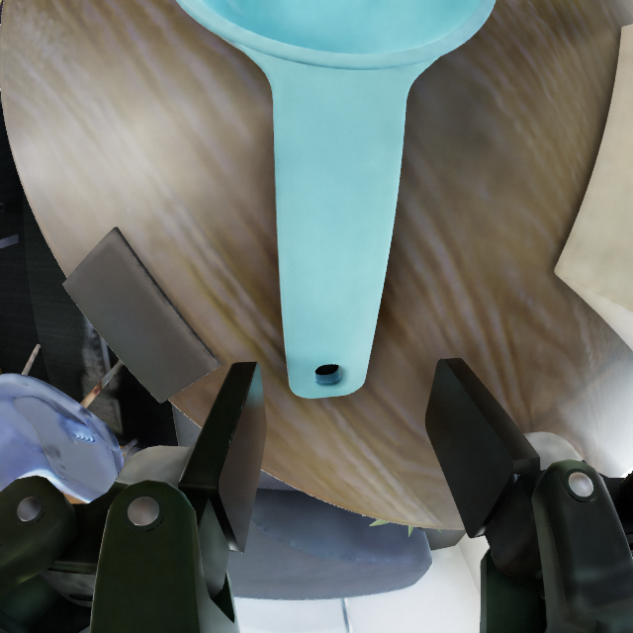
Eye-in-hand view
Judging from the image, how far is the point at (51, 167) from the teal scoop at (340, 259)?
~8.9 cm
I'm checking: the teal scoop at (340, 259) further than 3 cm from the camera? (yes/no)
yes
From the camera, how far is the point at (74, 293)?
Its depth is about 7.7 cm.
